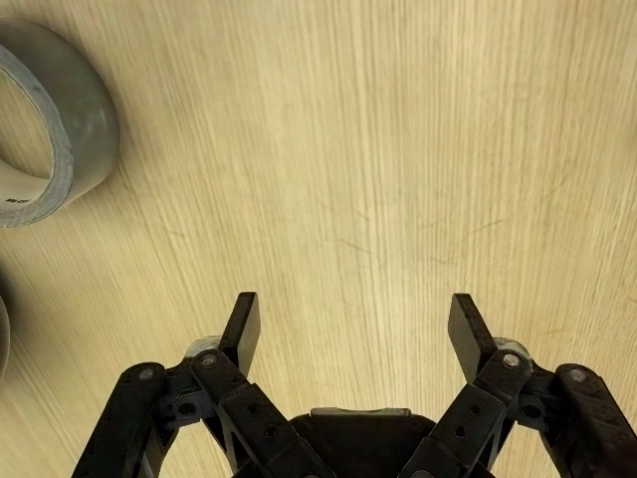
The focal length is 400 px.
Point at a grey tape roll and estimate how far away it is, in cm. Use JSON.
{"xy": [63, 106], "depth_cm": 17.9}
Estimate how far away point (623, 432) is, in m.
0.107
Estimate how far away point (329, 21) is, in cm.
20.4
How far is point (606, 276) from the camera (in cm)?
27.8
